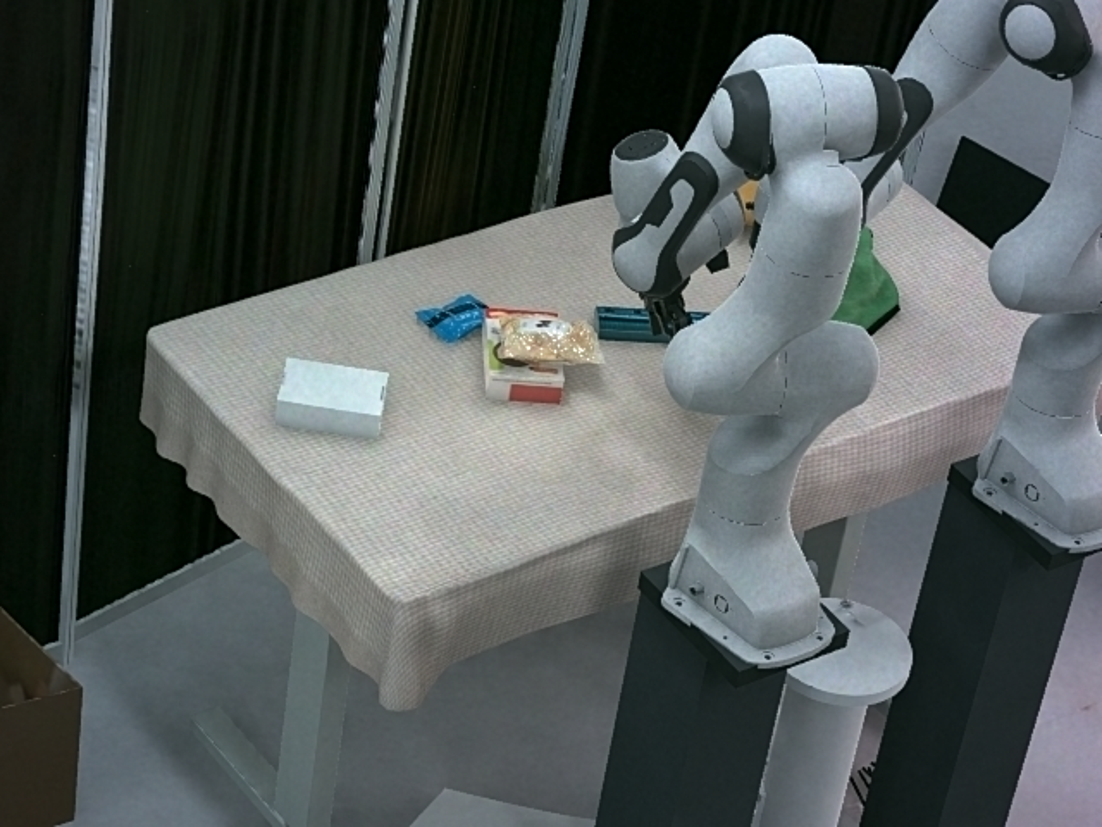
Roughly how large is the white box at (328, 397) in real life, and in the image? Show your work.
Real size ≈ 13.4 cm
Endpoints: (279, 390), (383, 406)
Size in the image = √((383 − 279)² + (406 − 390)²) = 105 px
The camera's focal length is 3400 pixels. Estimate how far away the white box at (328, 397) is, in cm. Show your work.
Distance = focal length × real size ÷ size in the image = 3400 × 13.4 ÷ 105 = 433.9 cm
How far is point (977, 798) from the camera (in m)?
4.68
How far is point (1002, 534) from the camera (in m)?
4.38
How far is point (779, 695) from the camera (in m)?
4.24
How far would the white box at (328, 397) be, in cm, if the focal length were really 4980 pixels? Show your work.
Distance = focal length × real size ÷ size in the image = 4980 × 13.4 ÷ 105 = 635.5 cm
